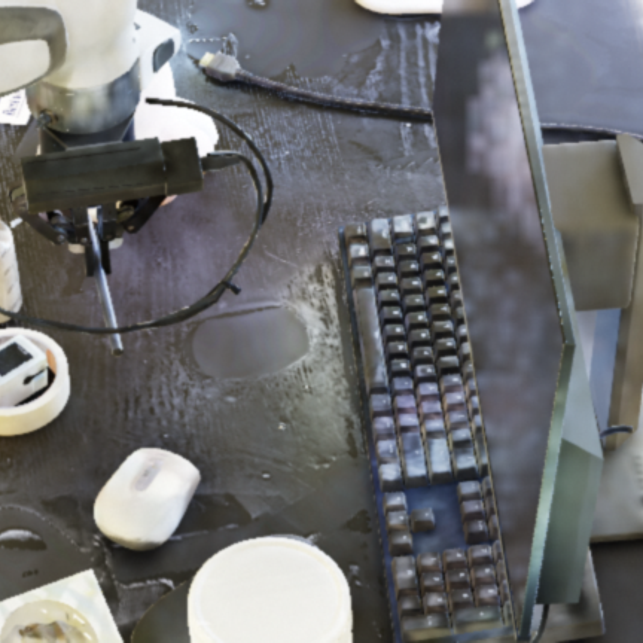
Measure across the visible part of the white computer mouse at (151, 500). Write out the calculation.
Physical span ≈ 6.3 cm
Edges: (110, 477), (181, 518)
Span in pixels = √((181 - 110)² + (518 - 477)²) = 82 px
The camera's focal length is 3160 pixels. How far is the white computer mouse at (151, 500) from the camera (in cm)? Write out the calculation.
Depth = focal length × physical span / span in pixels = 3160 × 6.3 / 82 = 242.8 cm
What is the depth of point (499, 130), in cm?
222.5
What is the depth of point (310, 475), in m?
2.447
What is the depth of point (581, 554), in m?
2.185
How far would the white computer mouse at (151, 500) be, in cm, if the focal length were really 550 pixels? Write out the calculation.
Depth = focal length × physical span / span in pixels = 550 × 6.3 / 82 = 42.3 cm
